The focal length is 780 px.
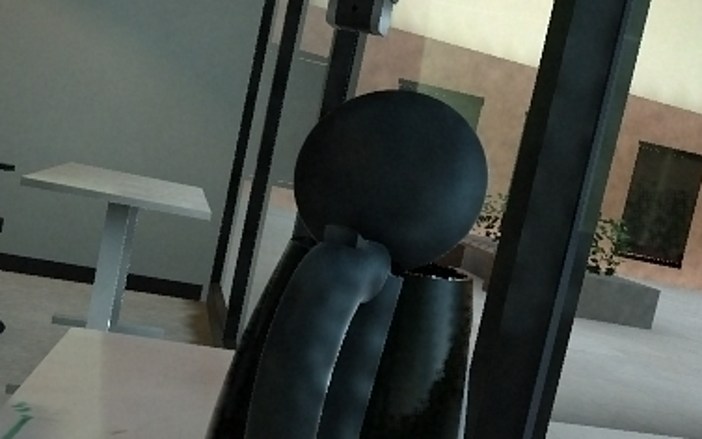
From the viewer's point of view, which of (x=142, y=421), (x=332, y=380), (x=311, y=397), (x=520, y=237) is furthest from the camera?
(x=520, y=237)

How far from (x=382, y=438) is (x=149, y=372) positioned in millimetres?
475

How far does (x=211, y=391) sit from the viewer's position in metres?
0.798

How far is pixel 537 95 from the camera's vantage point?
2.624 feet

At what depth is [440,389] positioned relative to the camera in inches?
16.69

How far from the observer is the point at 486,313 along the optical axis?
815mm

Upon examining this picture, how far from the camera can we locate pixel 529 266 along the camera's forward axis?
0.779m

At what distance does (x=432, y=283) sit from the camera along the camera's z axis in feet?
1.418

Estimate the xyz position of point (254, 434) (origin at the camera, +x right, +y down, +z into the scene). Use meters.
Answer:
(-0.042, 0.095, 0.341)

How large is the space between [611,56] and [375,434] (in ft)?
1.712

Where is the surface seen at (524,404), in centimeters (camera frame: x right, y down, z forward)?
(18.1, 19.4, 79.4)

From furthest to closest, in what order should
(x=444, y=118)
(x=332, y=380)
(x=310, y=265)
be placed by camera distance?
(x=444, y=118) > (x=332, y=380) > (x=310, y=265)

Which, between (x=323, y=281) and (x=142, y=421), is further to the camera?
(x=142, y=421)

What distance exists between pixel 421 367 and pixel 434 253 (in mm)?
63

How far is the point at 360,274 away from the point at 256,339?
105 millimetres

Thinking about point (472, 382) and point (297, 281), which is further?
point (472, 382)

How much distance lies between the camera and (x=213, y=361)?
2.977ft

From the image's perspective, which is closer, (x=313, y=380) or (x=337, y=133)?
(x=313, y=380)

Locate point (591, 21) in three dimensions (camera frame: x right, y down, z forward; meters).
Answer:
(0.238, -0.196, 0.764)

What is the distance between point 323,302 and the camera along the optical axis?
1.142 feet

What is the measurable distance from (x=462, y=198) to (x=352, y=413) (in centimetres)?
13.1

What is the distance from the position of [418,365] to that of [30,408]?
15.69 inches

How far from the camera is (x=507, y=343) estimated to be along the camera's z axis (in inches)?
30.81
